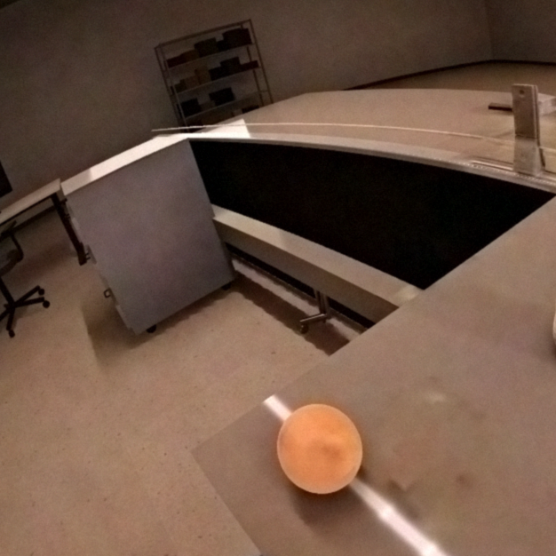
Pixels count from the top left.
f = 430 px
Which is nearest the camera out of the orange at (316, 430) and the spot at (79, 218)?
The orange at (316, 430) is the nearer one.
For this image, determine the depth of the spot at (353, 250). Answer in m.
I'd estimate 1.512 m.
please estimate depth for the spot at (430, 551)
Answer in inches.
It's 8.0 in away.
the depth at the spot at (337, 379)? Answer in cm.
Somewhere near 35.2 cm.
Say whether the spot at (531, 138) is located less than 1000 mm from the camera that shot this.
yes
